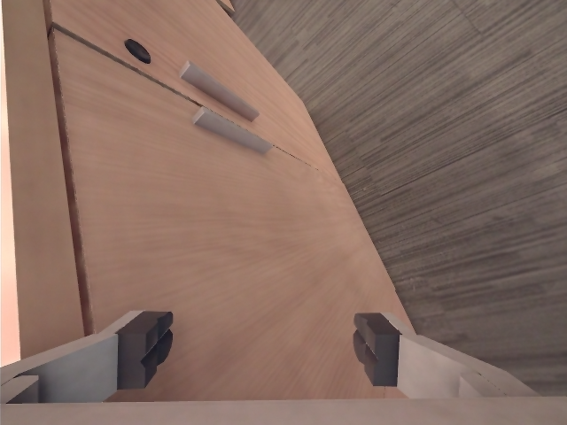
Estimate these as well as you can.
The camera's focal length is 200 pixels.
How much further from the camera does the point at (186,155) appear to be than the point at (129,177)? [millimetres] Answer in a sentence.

I'd say 52 mm.

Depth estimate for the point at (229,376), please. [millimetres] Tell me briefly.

Maybe 135 mm.

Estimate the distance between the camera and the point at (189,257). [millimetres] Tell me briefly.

Around 150 mm.

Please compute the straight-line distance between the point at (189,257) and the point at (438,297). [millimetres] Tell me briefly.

Around 886 mm, point to point.

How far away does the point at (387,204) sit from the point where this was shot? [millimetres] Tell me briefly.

Depth: 804 mm.

